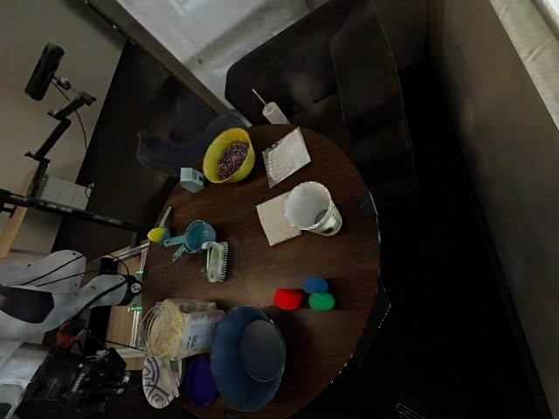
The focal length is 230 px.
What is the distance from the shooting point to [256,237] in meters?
0.584

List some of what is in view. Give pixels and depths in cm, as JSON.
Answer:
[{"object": "green block", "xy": [320, 298], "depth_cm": 39.8}, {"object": "teal measuring cup", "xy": [210, 238], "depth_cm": 61.1}, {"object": "yellow bowl", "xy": [247, 164], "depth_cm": 62.3}, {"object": "white cup", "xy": [311, 198], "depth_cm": 46.1}, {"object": "flat white square", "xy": [284, 153], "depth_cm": 62.5}, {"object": "dark blue bowl", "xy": [236, 351], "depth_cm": 50.2}]

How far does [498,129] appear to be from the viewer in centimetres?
78.9

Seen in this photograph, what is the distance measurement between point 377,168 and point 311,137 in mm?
582

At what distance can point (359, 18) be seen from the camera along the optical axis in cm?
109.4

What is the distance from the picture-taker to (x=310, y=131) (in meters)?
0.604

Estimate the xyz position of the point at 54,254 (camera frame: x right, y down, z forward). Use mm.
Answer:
(-722, 144, 729)

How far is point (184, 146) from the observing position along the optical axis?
201.2 cm

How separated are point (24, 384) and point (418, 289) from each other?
1493mm

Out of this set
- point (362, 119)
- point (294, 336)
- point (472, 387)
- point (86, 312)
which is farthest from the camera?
point (86, 312)

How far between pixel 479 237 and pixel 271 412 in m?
1.328

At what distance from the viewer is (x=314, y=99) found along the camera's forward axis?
1563 mm

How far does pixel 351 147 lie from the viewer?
3.594 ft

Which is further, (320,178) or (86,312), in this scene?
(86,312)

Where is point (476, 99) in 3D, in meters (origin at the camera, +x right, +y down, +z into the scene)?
(0.796, -0.443, 0.918)

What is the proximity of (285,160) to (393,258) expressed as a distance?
109.3cm

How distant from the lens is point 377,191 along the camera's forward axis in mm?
1200
